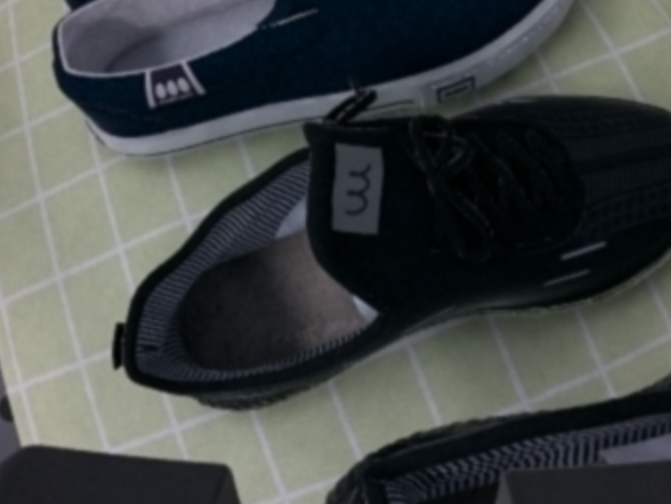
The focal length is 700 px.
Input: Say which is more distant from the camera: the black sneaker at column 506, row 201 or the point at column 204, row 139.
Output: The point at column 204, row 139
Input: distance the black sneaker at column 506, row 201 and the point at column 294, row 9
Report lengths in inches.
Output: Approximately 5.0in
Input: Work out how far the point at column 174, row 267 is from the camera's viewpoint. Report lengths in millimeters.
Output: Approximately 249mm
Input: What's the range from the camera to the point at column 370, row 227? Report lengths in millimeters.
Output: Approximately 224mm
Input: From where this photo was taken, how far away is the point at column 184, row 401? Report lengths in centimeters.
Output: Approximately 32.6cm
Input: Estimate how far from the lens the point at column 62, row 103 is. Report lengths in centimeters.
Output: Approximately 37.3cm
